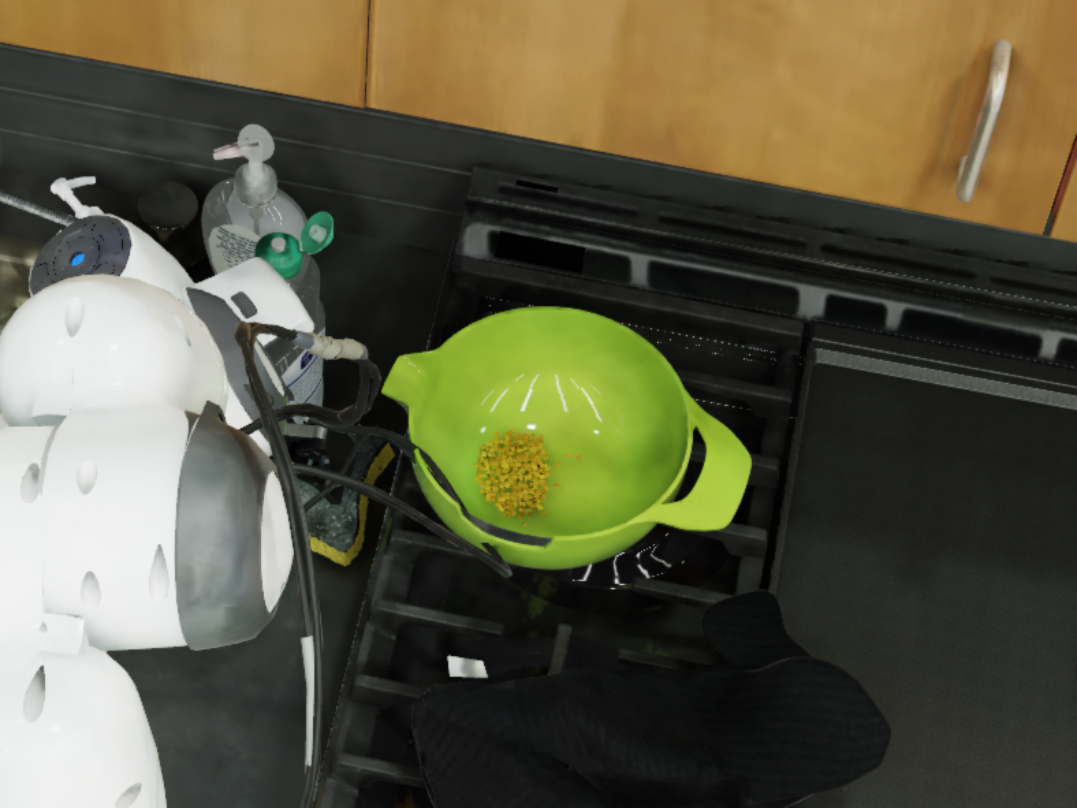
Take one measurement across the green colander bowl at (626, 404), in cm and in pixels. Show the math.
Physical size ≈ 19.2 cm
Opposite edges: (425, 495), (686, 389)
Size in the image = √((686 - 425)² + (495 - 389)²) = 282 px
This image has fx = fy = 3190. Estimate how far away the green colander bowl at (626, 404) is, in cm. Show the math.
Depth = focal length × physical size / size in the image = 3190 × 19.2 / 282 = 217.2 cm
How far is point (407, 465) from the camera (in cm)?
219.7
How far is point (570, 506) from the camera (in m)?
2.150
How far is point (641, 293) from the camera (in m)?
2.252
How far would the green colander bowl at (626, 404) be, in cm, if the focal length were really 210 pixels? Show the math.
Depth = focal length × physical size / size in the image = 210 × 19.2 / 282 = 14.3 cm
